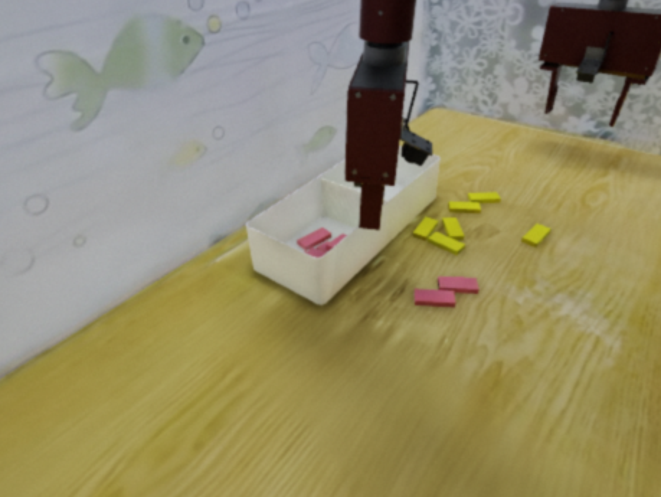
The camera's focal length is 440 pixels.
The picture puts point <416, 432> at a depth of 0.396 m.
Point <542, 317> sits 0.492 m from the camera.
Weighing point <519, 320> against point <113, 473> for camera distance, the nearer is point <113, 473>.
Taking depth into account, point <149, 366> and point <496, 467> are 0.333 m apart.
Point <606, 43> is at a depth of 0.626 m.
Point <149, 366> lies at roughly 0.461 m from the camera.
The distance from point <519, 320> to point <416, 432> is 0.180 m.
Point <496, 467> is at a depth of 0.371 m.
